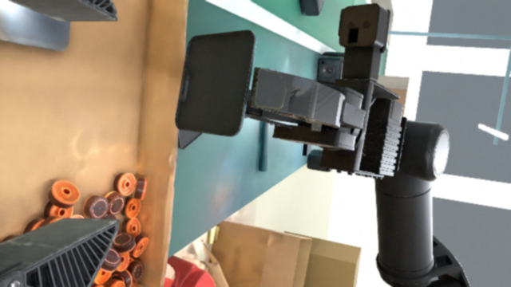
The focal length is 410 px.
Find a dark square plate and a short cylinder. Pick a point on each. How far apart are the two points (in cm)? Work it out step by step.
Dark square plate: at (222, 77), depth ≈ 29.7 cm
Short cylinder: at (122, 181), depth ≈ 47.9 cm
Difference in the image plane ≈ 16.0 cm
Depth difference = 47.9 - 29.7 = 18.2 cm
Distance = sqrt(difference in the image plane^2 + depth difference^2) = sqrt(16.0^2 + 18.2^2) = 24.2 cm
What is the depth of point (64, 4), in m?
0.151
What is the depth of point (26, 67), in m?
0.348
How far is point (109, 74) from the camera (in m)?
0.445
